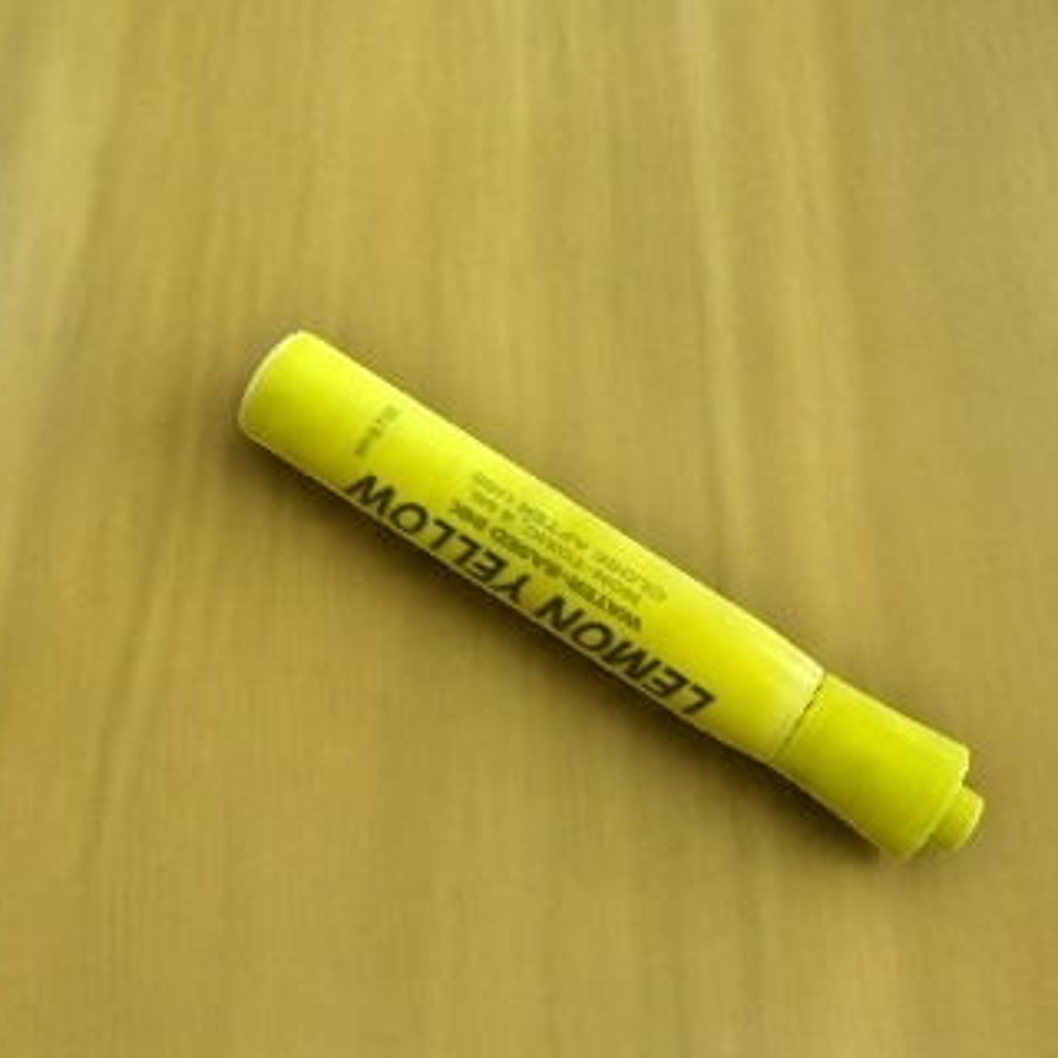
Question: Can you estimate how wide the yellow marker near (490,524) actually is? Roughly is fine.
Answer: 2 centimeters

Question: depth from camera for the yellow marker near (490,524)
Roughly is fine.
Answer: 19 centimeters

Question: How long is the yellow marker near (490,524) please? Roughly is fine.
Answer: 9 centimeters

